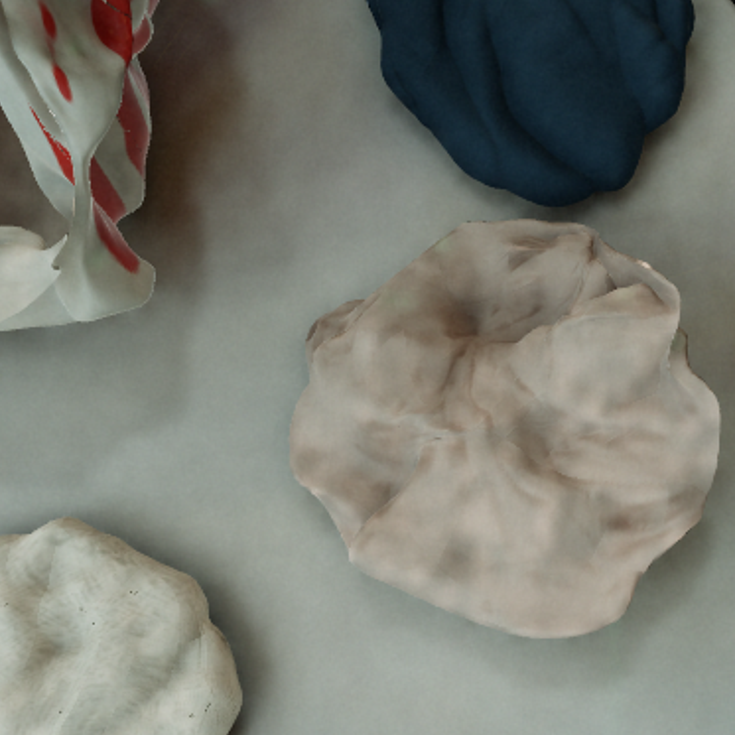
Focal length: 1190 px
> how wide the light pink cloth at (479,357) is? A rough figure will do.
16 cm
